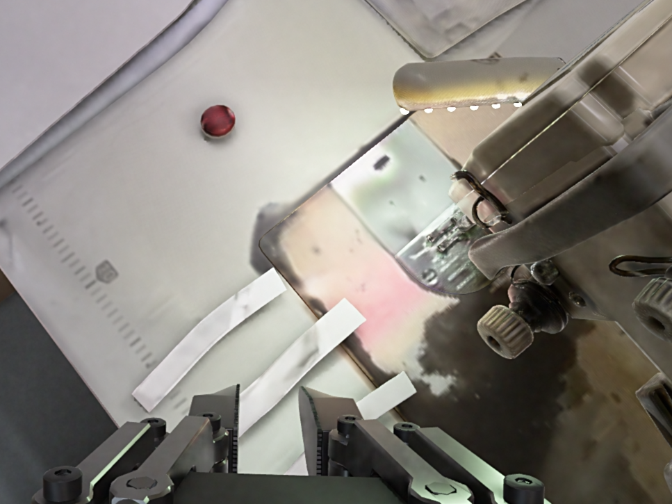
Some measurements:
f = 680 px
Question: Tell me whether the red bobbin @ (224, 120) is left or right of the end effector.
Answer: Left.

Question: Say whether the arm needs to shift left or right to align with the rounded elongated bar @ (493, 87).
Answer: Right.

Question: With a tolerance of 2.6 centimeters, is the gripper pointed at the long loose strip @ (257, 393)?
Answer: No.

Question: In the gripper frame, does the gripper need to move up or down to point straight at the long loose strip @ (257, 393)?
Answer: Down.

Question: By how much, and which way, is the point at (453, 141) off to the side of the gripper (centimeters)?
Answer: Right: 11.3 centimeters.

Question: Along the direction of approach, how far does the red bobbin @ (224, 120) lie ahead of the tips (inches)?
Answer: Around 6.3 inches.

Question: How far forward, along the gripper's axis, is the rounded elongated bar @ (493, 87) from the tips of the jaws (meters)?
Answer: Around 0.067 meters.

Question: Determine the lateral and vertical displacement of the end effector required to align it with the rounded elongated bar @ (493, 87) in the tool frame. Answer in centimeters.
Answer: Right: 9.9 centimeters; up: 11.3 centimeters.

